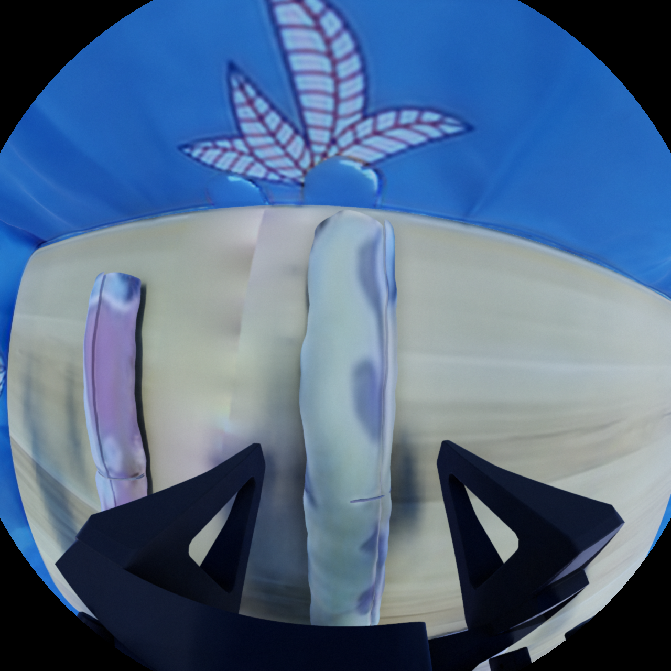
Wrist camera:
- Robot, how far are your fingertips from the pink rolled towel at (114, 416)? Roughly is fine.
- around 14 centimetres
- What's the horizontal offset of pixel (198, 253) from the tool tip in this view? Roughly is fine.
- left: 10 centimetres
- How far apart are the jaw tips and pixel (436, 400)? Roughly is fine.
- around 7 centimetres
- Along the approach axis only, how far from the fingertips to pixel (198, 253)? Roughly is fine.
- around 9 centimetres
